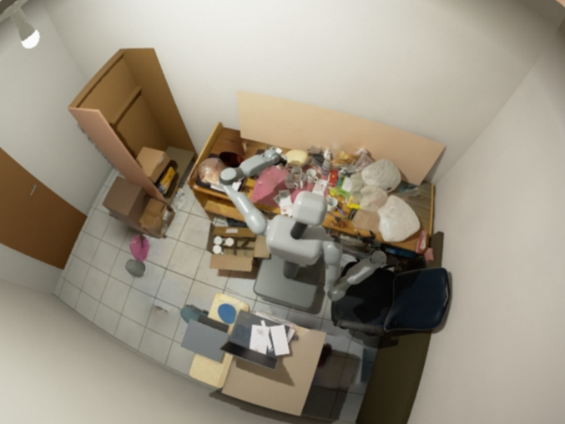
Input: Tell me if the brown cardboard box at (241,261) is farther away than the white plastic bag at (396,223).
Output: yes
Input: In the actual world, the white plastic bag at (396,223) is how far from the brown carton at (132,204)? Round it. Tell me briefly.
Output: ~8 ft
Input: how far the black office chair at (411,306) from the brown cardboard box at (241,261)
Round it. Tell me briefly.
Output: About 5 ft, straight-line.
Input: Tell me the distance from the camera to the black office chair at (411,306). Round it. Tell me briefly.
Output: Roughly 6 ft from the viewpoint.
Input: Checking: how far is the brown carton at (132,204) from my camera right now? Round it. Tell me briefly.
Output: Around 8 ft.
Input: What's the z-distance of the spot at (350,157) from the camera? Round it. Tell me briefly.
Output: Estimated at 7 ft.
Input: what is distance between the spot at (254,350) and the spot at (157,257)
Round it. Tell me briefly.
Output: Roughly 6 ft.
